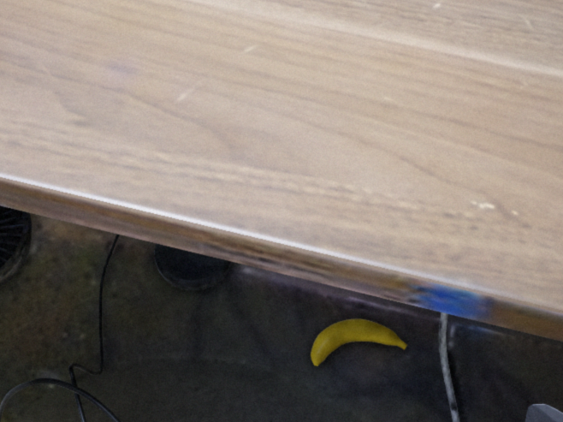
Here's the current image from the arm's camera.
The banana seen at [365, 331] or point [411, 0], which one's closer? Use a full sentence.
Of the two, point [411, 0] and the banana seen at [365, 331], the one nearest the camera is point [411, 0].
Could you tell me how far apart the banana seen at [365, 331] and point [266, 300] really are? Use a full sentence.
Taking depth into account, the banana seen at [365, 331] and point [266, 300] are 7.2 inches apart.
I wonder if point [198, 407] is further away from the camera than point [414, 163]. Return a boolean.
true
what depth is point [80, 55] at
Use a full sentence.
The camera is separated from point [80, 55] by 11.1 inches.
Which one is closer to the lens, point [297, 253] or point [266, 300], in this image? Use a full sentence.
In the comparison between point [297, 253] and point [266, 300], the closer to the camera is point [297, 253].
